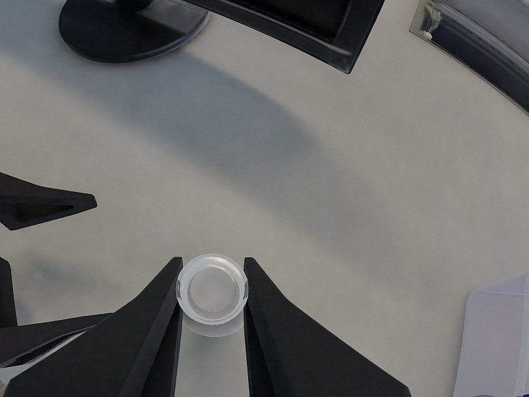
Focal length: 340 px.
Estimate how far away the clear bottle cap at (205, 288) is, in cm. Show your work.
Real size ≈ 2.1 cm
Opposite edges: (175, 288), (248, 288)
Size in the image = 248 - 175 = 73 px
Depth = focal length × real size / size in the image = 340 × 2.1 / 73 = 9.8 cm
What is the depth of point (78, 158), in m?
0.317
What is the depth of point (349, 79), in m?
0.363
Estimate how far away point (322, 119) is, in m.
0.339
